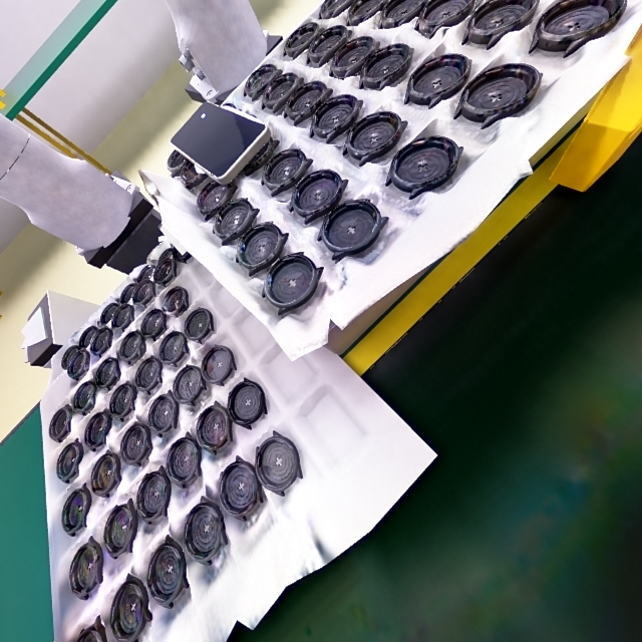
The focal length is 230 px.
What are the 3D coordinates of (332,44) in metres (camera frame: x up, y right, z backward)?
(0.314, 0.013, -0.261)

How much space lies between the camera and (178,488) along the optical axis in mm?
255

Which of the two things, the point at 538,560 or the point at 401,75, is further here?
the point at 401,75

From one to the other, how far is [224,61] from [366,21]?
338 mm

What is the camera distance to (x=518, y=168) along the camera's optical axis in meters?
0.138

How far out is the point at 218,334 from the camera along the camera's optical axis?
0.958 feet

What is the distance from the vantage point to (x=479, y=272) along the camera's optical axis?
22.0 cm

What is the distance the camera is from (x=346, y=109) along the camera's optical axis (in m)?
0.218

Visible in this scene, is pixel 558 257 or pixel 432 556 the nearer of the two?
pixel 432 556

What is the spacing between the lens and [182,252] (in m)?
0.319

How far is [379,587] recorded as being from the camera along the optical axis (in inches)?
7.01

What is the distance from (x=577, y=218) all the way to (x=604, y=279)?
0.202 feet

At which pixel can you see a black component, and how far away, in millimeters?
(95, 441), 319 millimeters

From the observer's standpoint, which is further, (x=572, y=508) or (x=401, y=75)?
(x=401, y=75)

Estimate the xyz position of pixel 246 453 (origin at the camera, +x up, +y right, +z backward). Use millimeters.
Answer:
(-134, -75, -231)

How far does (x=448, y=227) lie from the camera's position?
5.56 inches

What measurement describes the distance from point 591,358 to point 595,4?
9.86 inches

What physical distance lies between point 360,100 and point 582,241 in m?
0.231
